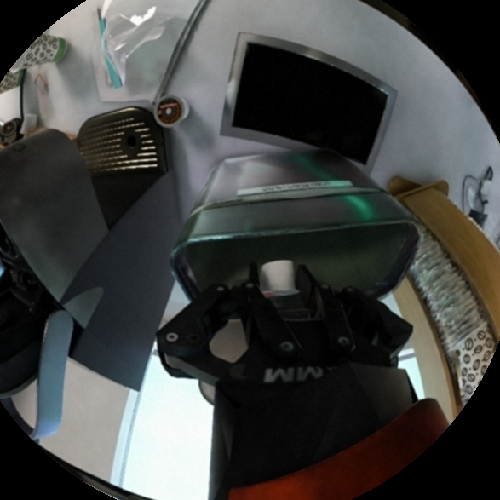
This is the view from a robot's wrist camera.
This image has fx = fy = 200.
[INFO] end effector tip to the white coffee capsule near (166,110) distance: 10.3 inches
[INFO] lateral correction for the clear zip bag near (116,69): left: 9.1 inches
[INFO] required vertical gripper shift to the clear zip bag near (116,69), wrist frame: up: 11.3 inches
